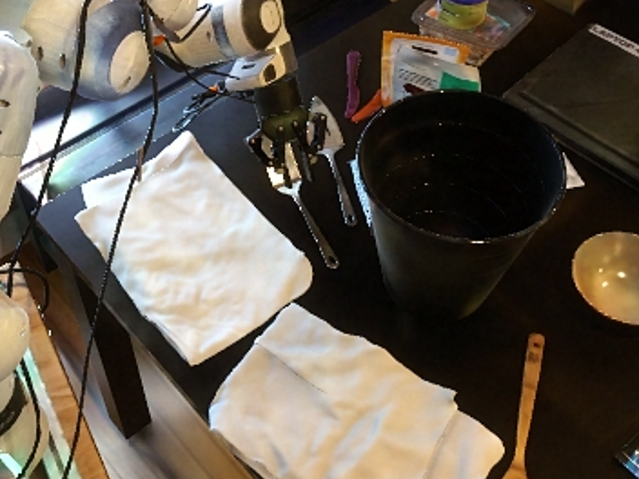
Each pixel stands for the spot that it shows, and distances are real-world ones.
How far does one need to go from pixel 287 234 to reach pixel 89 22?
0.648 metres

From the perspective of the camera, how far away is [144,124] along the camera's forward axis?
206.4 cm

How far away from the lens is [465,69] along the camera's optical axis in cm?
146.1

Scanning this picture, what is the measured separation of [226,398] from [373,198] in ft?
1.161

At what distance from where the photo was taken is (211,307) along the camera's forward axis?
1404mm

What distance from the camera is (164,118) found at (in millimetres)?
2075

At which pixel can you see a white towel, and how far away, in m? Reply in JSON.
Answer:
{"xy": [215, 267], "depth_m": 1.451}

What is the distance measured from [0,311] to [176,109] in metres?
1.222

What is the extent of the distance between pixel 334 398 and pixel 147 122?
995 millimetres

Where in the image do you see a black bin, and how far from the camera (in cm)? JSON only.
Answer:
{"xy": [443, 156], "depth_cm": 139.7}

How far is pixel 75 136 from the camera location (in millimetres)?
2037

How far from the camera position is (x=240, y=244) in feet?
4.820

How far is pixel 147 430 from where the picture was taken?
2103 mm

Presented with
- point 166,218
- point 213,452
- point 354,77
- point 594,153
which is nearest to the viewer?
point 166,218

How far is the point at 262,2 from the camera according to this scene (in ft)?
4.238

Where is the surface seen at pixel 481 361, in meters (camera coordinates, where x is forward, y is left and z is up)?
(1.369, -0.236, -0.178)

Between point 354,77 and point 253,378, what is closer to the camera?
point 253,378

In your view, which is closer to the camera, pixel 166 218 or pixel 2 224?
pixel 166 218

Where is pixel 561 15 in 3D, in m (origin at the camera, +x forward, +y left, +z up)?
(1.841, -0.479, 0.444)
